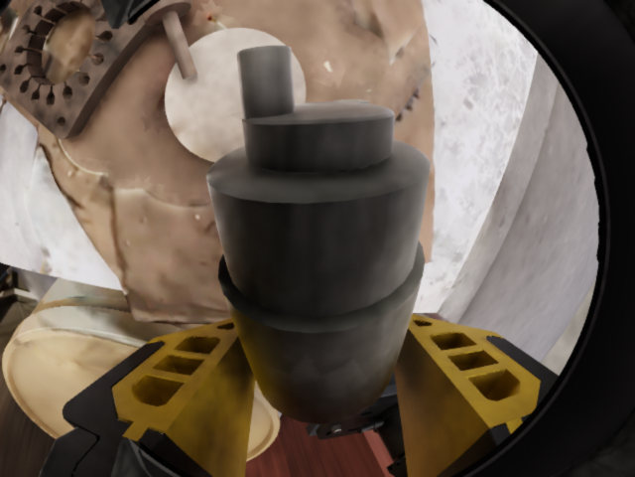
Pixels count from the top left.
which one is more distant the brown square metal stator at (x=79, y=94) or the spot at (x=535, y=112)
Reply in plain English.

The more distant is the spot at (x=535, y=112).

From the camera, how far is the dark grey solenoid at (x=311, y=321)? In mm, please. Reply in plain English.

Estimated at 47 mm.

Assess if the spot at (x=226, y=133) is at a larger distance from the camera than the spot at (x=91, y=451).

Yes

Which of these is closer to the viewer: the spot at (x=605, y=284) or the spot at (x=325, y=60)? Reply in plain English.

Looks like the spot at (x=605, y=284).

